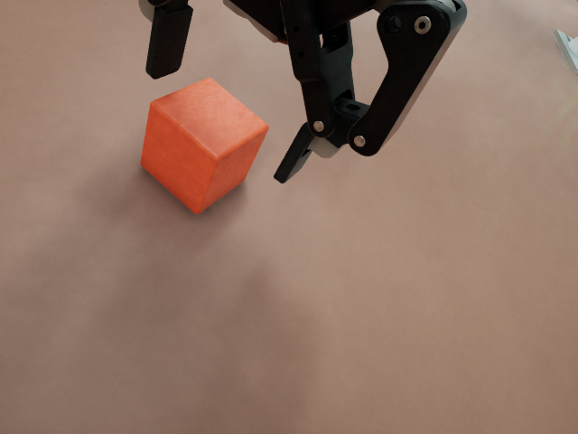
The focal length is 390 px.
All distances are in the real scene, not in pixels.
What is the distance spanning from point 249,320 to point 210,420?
2.10 inches

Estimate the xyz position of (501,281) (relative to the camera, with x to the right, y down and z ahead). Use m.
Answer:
(0.168, 0.051, 0.321)

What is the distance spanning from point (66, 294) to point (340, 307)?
0.152m

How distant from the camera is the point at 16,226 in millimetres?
193

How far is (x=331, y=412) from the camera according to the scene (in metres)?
0.204

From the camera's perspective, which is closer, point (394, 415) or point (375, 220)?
point (394, 415)

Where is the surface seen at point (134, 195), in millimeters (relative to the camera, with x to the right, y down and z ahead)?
(-92, -13, 231)

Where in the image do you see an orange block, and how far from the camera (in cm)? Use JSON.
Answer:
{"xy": [198, 168], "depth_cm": 21.5}

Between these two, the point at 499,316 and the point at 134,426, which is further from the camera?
the point at 499,316

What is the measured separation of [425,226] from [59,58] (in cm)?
30.2

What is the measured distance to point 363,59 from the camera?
0.459m

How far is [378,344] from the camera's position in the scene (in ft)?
0.785

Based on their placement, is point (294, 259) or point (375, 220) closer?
point (294, 259)

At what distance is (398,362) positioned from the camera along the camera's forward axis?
23.8cm

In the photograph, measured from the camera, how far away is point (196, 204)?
0.233 m

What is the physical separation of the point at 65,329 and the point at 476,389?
0.236 metres

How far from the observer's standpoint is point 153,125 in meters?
0.216

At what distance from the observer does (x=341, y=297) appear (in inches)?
9.79
